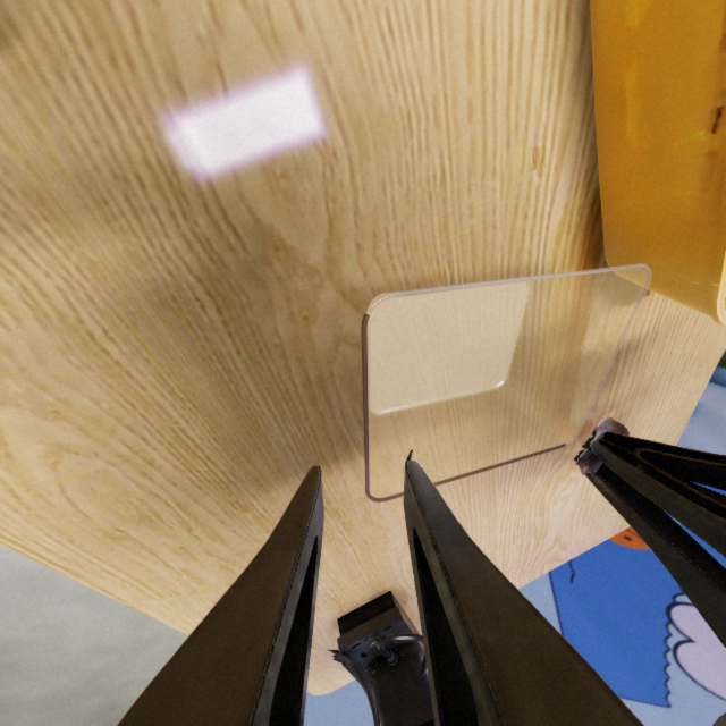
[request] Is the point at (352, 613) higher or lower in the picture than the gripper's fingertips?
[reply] The point at (352, 613) is lower in the picture.
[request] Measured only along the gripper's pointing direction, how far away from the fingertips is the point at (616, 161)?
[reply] About 10.1 cm along the axis.
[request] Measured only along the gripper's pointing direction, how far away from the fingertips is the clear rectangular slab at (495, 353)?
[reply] About 10.0 cm along the axis.
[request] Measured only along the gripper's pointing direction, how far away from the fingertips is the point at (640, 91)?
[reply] About 8.6 cm along the axis.
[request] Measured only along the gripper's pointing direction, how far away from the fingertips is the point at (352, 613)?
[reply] About 6.1 cm along the axis.
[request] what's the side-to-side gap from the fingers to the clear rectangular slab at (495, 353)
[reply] It's 8.7 cm to the right.
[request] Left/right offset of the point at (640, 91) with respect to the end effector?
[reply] 10.9 cm to the right, roughly.
